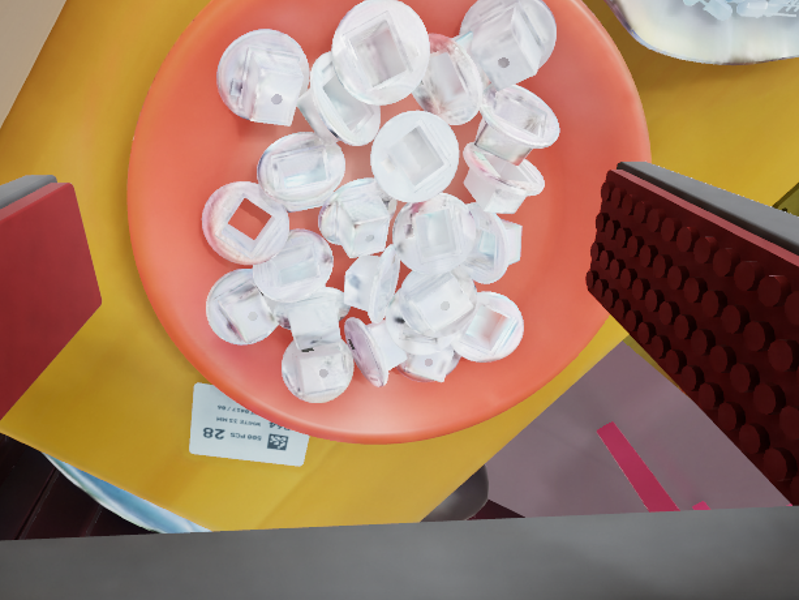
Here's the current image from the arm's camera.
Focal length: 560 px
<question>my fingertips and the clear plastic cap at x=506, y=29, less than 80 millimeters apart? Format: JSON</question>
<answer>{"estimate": false}</answer>
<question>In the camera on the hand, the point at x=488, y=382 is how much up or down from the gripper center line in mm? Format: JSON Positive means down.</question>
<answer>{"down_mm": 116}</answer>
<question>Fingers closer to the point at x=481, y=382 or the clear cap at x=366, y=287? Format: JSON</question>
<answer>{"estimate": "clear cap at x=366, y=287"}</answer>
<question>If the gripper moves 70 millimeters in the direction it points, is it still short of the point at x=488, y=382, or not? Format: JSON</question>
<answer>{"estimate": true}</answer>
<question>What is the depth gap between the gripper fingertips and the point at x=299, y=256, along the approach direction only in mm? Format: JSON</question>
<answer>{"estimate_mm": 118}</answer>
